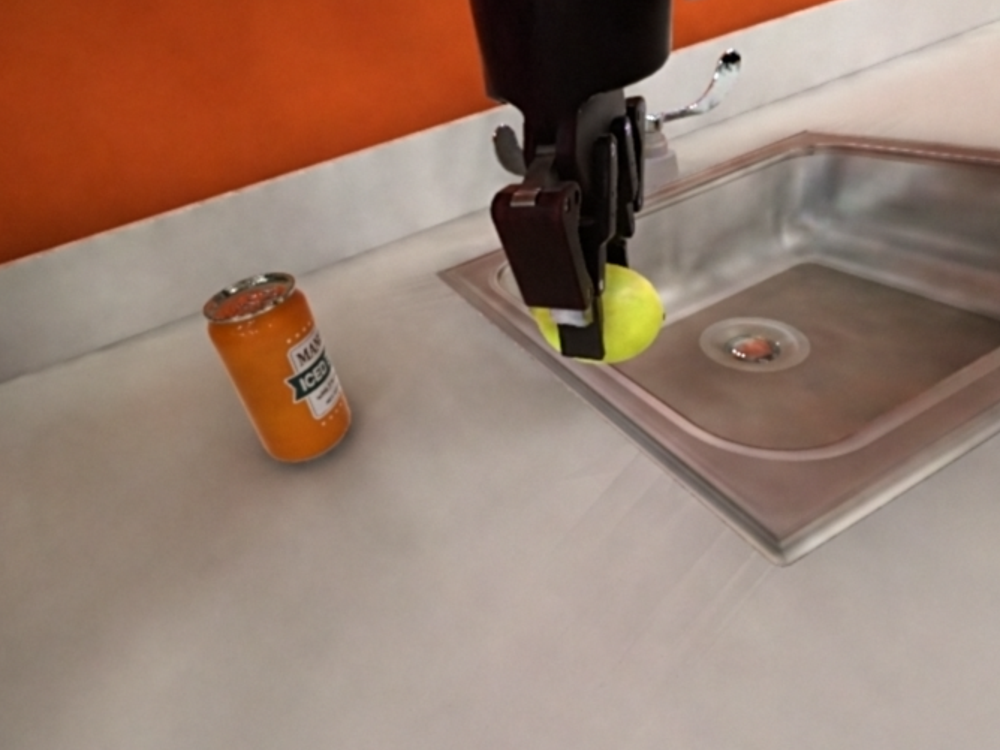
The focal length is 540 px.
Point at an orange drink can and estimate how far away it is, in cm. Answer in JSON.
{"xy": [271, 333], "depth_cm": 28.5}
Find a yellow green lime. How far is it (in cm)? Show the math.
Location: (639, 327)
Edge pixels: (610, 362), (641, 275)
Size in pixels = √((641 - 610)² + (362 - 275)²) = 92 px
True size ≈ 4.5 cm
Distance = focal length × true size / size in pixels = 540 × 4.5 / 92 = 26.4 cm
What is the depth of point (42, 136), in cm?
48.3
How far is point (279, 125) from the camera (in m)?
0.551
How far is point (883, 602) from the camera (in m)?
0.195
